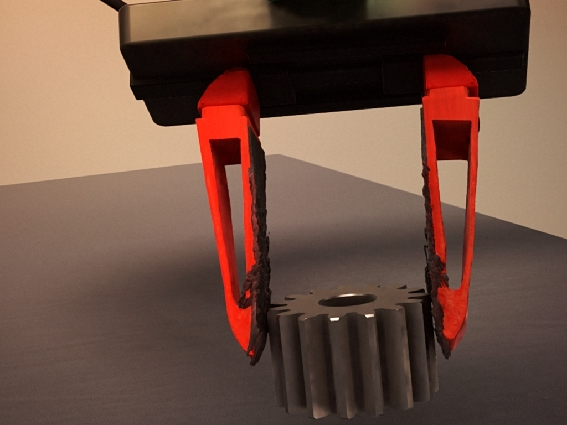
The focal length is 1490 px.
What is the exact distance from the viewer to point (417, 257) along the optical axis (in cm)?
85.1

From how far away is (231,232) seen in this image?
0.396m

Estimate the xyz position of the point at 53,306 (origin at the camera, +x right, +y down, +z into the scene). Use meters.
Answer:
(-0.123, 0.050, 0.797)

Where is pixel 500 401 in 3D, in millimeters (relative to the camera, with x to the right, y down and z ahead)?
(81, 71, 557)

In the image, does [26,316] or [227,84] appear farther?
[26,316]

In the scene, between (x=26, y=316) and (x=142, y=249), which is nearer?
(x=26, y=316)

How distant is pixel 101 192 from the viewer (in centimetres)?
124.3

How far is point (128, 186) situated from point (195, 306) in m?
0.515

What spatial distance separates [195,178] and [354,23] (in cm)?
90.5

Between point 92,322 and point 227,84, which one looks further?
point 92,322

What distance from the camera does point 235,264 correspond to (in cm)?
39.2

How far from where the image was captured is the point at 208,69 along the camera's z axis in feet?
1.325

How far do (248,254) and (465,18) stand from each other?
0.270ft

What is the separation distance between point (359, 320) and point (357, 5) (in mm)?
83

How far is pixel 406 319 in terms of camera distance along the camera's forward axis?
374 millimetres

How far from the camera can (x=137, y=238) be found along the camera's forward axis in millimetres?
996

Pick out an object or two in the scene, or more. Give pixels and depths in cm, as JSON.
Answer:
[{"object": "metal planetary gear", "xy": [365, 367], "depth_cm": 36.7}]

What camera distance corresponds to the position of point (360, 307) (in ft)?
1.224
